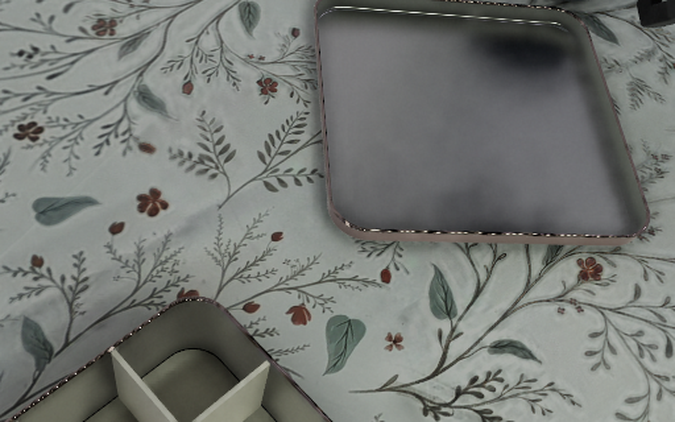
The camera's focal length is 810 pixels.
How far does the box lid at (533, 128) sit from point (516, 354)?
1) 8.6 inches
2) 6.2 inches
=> 2
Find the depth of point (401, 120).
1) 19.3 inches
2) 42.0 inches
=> 1
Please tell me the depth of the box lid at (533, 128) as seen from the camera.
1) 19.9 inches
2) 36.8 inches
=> 1
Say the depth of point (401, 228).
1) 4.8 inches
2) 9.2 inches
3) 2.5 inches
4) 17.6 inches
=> 4
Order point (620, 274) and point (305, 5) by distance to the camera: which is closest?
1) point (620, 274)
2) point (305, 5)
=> 1
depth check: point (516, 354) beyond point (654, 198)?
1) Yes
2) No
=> 2
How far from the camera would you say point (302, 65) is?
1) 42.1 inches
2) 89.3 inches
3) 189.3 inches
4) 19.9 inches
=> 4
